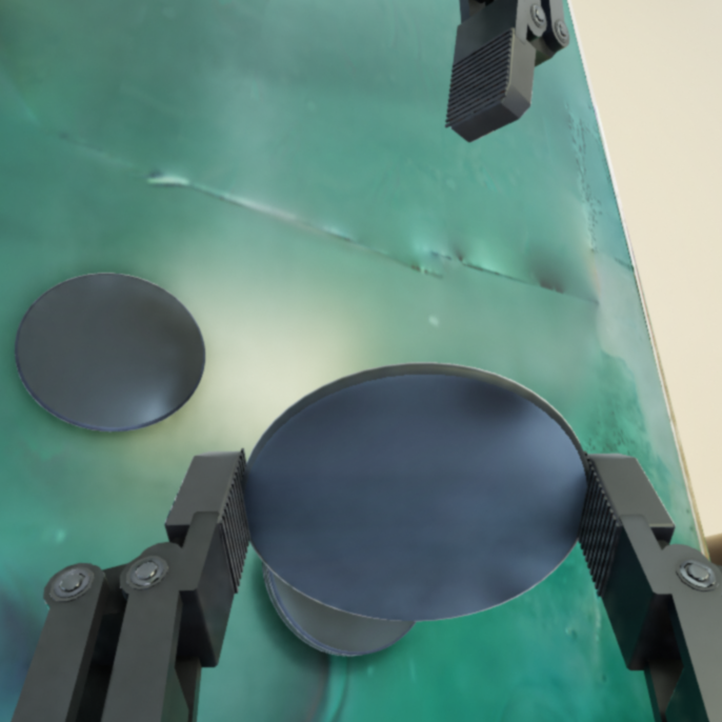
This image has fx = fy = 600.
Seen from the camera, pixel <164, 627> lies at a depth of 7.8 centimetres.
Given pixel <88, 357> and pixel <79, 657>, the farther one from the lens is pixel <88, 357>.
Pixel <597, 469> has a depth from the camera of 10.2 centimetres.
